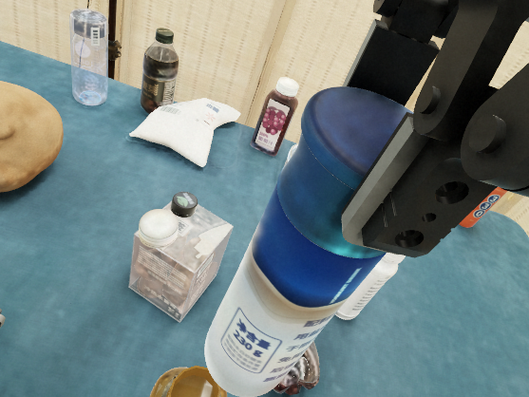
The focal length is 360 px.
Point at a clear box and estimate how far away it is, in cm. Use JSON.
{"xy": [198, 254], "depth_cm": 40.4}
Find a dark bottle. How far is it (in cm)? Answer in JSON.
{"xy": [166, 67], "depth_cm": 65.7}
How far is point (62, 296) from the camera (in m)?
0.43
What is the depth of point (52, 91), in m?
0.68
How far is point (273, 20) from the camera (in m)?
1.19
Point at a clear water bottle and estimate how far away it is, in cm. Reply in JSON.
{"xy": [84, 84], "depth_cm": 64.7}
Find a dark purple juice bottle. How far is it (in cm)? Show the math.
Pixel: (284, 106)
Endpoints: (259, 116), (288, 128)
Size in pixels = √((288 - 259)² + (128 - 116)²) = 31 px
Actual size ≈ 6.1 cm
Depth = focal length × actual size / size in pixels = 360 × 6.1 / 31 = 70.8 cm
